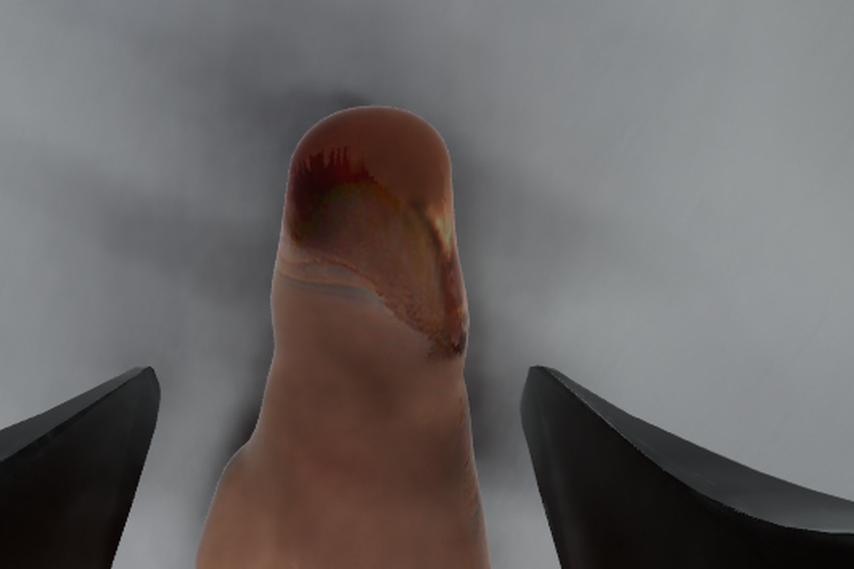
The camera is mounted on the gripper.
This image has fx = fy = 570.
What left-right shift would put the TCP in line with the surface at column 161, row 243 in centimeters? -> left: 5.2
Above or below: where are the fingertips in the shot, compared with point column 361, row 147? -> below
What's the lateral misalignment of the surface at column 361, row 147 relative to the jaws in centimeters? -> right: 0.4
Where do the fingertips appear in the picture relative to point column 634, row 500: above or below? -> above
